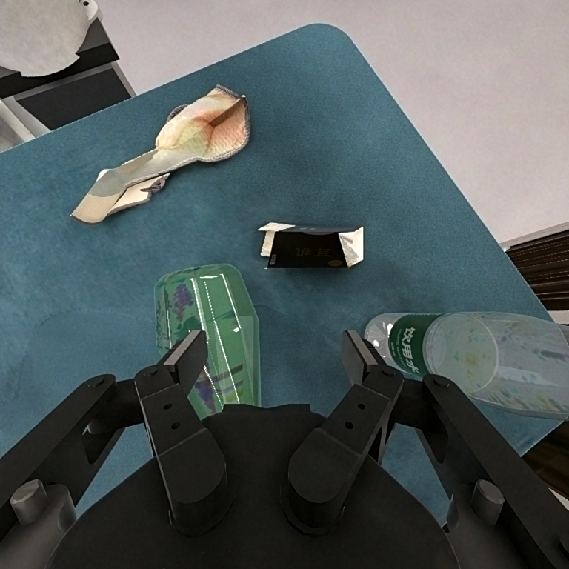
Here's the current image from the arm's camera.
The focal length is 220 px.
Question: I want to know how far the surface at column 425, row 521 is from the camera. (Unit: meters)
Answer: 0.048 m

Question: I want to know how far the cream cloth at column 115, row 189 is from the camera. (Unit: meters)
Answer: 0.276 m

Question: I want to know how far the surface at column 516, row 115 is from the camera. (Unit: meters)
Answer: 1.250 m

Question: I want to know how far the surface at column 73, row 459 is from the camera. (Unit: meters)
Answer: 0.069 m

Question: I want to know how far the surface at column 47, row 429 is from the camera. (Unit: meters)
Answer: 0.068 m

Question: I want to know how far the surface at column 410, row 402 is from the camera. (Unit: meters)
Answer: 0.088 m

